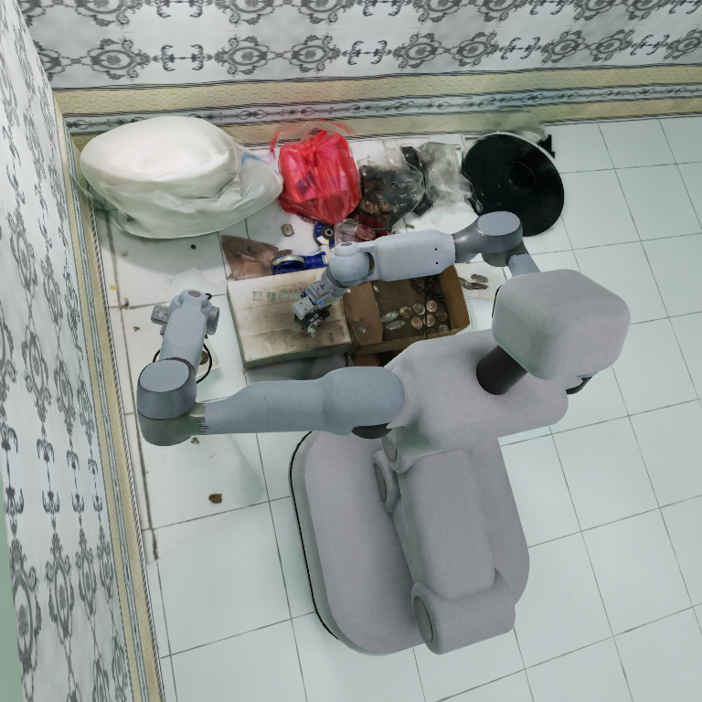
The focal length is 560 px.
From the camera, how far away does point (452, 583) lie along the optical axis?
1215mm

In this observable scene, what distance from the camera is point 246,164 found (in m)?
1.644

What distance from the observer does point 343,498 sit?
1389mm

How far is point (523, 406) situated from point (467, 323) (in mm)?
818

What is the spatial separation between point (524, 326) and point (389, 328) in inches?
43.00

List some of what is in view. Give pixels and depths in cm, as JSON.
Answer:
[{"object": "red plastic bag", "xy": [320, 153], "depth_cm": 176.7}, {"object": "off-white rectangular block", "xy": [270, 335], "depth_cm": 162.6}, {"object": "clear plastic bag", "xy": [435, 164], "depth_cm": 195.1}, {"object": "white sack", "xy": [183, 171], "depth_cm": 144.9}]

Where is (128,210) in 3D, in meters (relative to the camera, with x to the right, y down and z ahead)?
(-0.625, -0.394, 1.563)

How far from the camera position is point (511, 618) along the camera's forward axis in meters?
1.228

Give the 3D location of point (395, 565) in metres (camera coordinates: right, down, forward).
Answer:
(0.110, 0.530, 1.375)

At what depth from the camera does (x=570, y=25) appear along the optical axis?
170.9 cm

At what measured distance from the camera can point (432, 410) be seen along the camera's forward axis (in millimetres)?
944

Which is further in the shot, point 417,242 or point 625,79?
point 625,79

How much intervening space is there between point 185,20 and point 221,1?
0.337ft

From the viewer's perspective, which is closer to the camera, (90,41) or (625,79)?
(90,41)

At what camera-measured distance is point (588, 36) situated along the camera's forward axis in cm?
177.9

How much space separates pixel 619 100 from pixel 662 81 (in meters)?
0.156

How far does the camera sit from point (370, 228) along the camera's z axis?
1.871 metres
